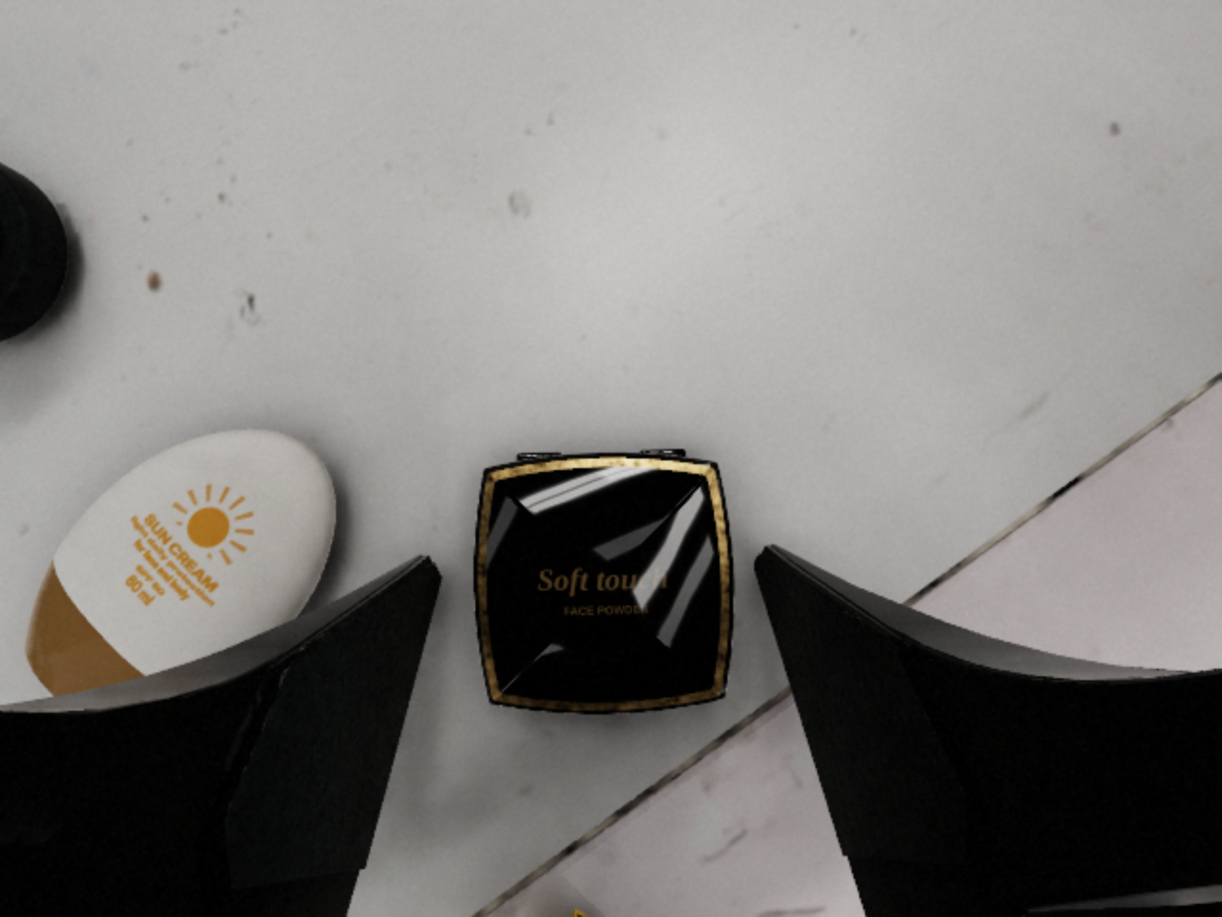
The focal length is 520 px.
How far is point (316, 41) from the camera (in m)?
0.16
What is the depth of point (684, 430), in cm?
15.5
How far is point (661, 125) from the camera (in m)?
0.16
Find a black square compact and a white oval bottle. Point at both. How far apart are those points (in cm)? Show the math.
Black square compact: at (652, 604), depth ≈ 13.5 cm
White oval bottle: at (262, 503), depth ≈ 13.6 cm
Gap in the image plane ≈ 10.5 cm
Depth gap = 13.6 − 13.5 = 0.1 cm
Total distance = √(gap in the image plane² + depth gap²) = √(10.5² + 0.1²) = 10.5 cm
